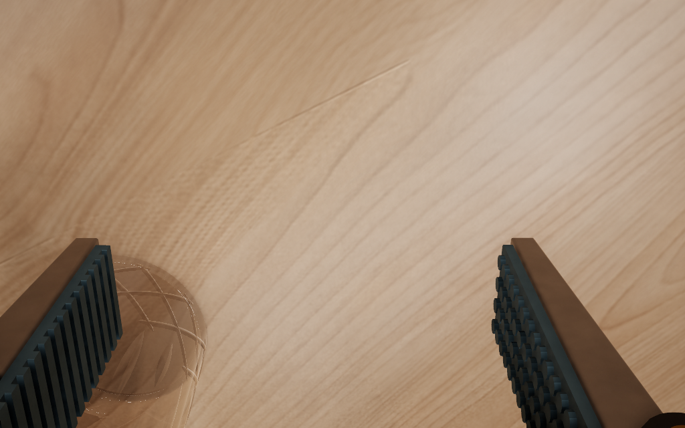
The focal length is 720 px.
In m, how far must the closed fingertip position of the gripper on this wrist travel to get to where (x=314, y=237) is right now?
0.110

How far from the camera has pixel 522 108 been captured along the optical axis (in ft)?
0.838

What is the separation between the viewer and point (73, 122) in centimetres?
26.1

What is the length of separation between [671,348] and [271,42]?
0.653 ft

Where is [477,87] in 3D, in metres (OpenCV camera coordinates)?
(0.047, -0.044, 0.253)

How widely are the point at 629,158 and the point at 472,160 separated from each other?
2.22 inches

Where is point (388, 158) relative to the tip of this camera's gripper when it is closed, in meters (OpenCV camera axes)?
(0.025, -0.032, 0.097)

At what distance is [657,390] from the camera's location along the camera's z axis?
301 mm

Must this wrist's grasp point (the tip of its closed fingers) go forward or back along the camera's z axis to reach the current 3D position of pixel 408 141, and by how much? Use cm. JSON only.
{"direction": "forward", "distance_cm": 9.4}

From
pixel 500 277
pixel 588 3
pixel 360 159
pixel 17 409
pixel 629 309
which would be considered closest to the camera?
pixel 17 409

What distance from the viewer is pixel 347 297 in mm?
287

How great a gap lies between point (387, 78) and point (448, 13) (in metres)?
0.030

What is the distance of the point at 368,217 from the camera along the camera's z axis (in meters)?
0.273

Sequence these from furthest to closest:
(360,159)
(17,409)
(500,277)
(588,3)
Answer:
(360,159), (588,3), (500,277), (17,409)

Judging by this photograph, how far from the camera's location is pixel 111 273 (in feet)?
0.499

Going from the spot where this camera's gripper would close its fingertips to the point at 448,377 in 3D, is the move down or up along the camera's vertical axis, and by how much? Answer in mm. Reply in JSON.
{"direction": "down", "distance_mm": 56}

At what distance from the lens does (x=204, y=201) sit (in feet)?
0.893

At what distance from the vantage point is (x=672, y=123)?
0.257 meters

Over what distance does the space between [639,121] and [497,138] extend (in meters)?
0.050

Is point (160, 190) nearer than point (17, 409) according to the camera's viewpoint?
No

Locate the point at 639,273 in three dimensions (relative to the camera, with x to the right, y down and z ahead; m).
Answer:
(0.115, 0.023, 0.280)

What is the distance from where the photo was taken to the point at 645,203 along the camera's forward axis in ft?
0.881

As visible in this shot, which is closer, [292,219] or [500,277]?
[500,277]

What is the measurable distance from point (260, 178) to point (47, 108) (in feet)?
0.262

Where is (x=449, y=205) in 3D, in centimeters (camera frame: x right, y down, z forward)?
(4.0, -0.3, 27.1)

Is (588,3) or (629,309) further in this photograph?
(629,309)

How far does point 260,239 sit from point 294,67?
0.068 m
